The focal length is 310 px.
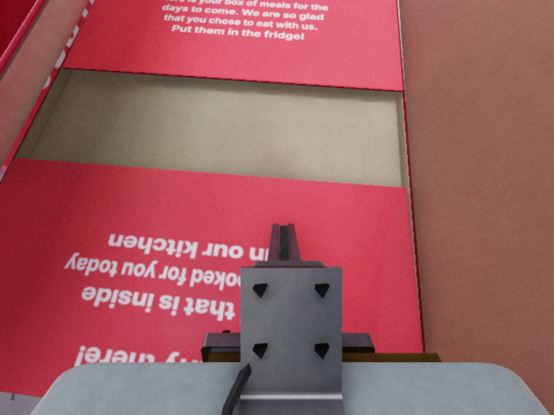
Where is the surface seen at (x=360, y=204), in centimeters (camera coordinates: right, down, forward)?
(6.0, -0.2, 22.1)

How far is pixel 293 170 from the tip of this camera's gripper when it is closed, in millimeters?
72

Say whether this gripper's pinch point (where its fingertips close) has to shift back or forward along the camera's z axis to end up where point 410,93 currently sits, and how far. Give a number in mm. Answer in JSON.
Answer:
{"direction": "forward", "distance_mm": 59}

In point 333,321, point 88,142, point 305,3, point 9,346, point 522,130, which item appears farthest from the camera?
point 305,3

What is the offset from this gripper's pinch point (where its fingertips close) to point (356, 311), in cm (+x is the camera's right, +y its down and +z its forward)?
(4.5, 4.1, -0.7)

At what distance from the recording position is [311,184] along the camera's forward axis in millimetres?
228

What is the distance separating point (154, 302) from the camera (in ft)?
0.641

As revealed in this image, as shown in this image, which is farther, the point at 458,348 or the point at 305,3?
the point at 305,3

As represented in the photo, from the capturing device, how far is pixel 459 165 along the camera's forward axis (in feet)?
0.631

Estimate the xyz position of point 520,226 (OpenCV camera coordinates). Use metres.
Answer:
(0.116, 0.009, 0.148)

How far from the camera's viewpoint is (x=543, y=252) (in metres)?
0.136

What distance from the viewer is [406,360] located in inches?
4.03

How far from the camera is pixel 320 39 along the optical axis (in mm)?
289

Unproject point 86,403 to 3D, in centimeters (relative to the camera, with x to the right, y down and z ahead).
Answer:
(-5.2, 5.3, 8.4)

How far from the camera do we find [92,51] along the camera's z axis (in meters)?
0.284

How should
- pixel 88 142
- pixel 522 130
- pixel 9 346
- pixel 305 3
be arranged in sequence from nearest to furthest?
1. pixel 522 130
2. pixel 9 346
3. pixel 88 142
4. pixel 305 3

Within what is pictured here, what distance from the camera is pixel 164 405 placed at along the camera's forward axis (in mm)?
84

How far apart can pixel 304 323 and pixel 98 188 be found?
20.6cm

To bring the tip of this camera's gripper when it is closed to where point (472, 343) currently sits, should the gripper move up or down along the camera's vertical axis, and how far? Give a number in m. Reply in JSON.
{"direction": "down", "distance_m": 0.047}

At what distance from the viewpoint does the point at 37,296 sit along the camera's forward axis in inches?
7.77

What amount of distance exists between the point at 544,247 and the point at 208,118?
24.0 cm

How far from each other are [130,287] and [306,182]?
139 mm

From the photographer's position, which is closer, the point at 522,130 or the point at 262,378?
the point at 262,378

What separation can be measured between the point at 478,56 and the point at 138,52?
27.2 centimetres

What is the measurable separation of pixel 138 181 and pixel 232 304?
0.379 feet

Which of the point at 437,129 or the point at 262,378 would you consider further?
the point at 437,129

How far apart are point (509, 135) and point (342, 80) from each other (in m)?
0.143
